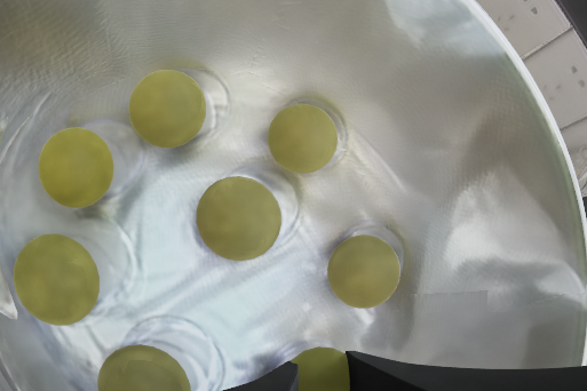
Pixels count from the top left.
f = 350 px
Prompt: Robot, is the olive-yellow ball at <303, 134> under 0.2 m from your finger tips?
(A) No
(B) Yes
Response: (B)

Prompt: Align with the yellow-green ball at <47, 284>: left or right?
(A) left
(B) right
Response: (A)

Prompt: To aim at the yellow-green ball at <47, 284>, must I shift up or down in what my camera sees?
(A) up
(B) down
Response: (A)

